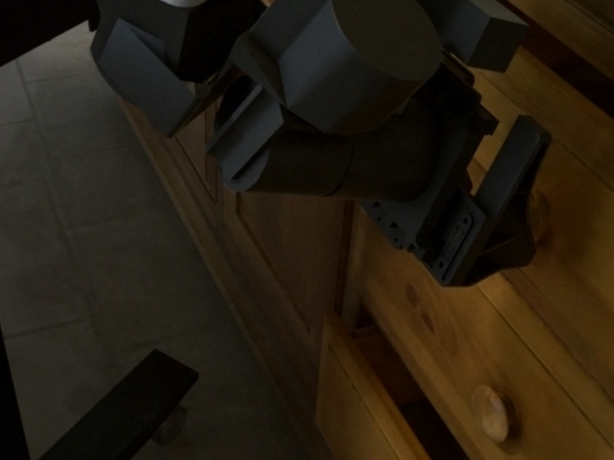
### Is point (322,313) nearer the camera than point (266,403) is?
Yes.

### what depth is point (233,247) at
55.0 inches.

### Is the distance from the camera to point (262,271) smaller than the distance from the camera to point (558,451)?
No.

